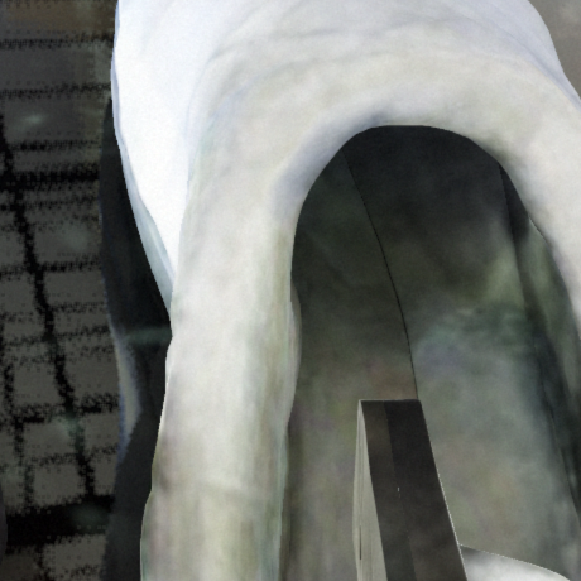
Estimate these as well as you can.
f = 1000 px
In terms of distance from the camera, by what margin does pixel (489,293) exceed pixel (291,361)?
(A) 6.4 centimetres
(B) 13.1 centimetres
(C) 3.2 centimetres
A
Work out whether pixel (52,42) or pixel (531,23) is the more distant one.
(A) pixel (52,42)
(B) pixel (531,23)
A
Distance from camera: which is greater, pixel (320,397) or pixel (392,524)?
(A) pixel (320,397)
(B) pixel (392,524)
A
